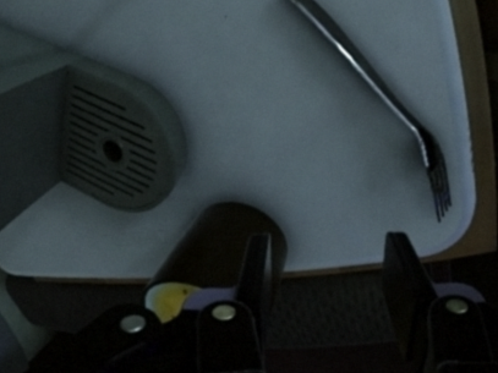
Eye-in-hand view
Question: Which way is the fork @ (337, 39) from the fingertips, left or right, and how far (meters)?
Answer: 0.014 meters to the right, approximately.

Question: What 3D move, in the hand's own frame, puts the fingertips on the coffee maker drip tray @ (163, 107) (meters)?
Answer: The gripper should go 0.105 meters to the left, 0.024 meters up and 0.162 meters forward.

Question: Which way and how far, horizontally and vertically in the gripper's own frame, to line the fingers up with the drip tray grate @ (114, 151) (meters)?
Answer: The alignment correction needed for the drip tray grate @ (114, 151) in the gripper frame is 0.154 meters to the left and 0.012 meters down.

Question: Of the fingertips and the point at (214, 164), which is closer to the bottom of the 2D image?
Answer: The fingertips are closer to the bottom edge than the point at (214, 164).

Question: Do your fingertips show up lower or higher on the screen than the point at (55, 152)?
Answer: The fingertips are lower in the image.

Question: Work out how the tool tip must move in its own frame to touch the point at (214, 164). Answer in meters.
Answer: Measured from the fingertips in the gripper's frame, the point at (214, 164) lies 0.073 meters to the left, 0.024 meters down and 0.180 meters forward.

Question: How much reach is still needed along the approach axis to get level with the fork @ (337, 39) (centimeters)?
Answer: Roughly 13.7 centimeters ahead of the tips.

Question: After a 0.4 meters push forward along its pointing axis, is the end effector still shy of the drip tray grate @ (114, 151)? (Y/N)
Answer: N

